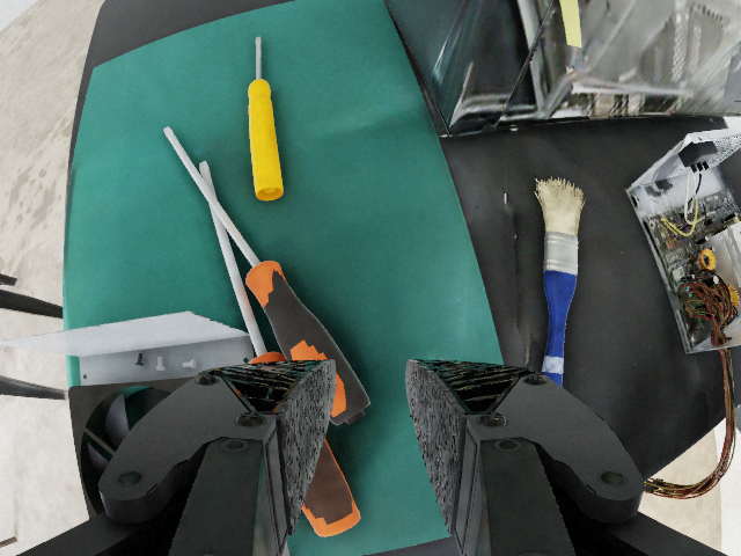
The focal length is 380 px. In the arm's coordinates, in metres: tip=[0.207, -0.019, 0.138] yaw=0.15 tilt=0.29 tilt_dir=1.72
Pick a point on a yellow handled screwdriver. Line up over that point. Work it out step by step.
Yellow handled screwdriver: pixel (262, 155)
Spot straight below the gripper: (370, 374)
Error right in the picture ≈ -0.071 m
Error up in the picture ≈ 0.137 m
Picture right, in the arm's axes = (cos(yaw), sin(yaw)) = (cos(0.15), sin(0.15)) = (0.989, 0.149)
Picture up, in the arm's axes = (-sin(yaw), cos(yaw)) = (-0.149, 0.989)
Move = error right × picture right + error up × picture up = -0.071 × (0.989, 0.149) + 0.137 × (-0.149, 0.989) = (-0.091, 0.125) m
New position = tip + move = (0.207, -0.019) + (-0.091, 0.125) = (0.116, 0.106) m
Length of the move = √((-0.091)² + 0.125²) = 0.155 m
Already lined up (within 0.02 m)? 0.155 ≥ 0.02, so no
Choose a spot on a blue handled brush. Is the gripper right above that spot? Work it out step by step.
Blue handled brush: pixel (563, 276)
Spot straight below the gripper: (370, 374)
Error right in the picture ≈ 0.125 m
Error up in the picture ≈ 0.057 m
Picture right, in the arm's axes = (cos(yaw), sin(yaw)) = (cos(0.15), sin(0.15)) = (0.989, 0.149)
Picture up, in the arm's axes = (-sin(yaw), cos(yaw)) = (-0.149, 0.989)
Move = error right × picture right + error up × picture up = 0.125 × (0.989, 0.149) + 0.057 × (-0.149, 0.989) = (0.115, 0.075) m
New position = tip + move = (0.207, -0.019) + (0.115, 0.075) = (0.322, 0.056) m
Length of the move = √(0.115² + 0.075²) = 0.137 m
Lined up (within 0.02 m)? 0.137 ≥ 0.02, so no
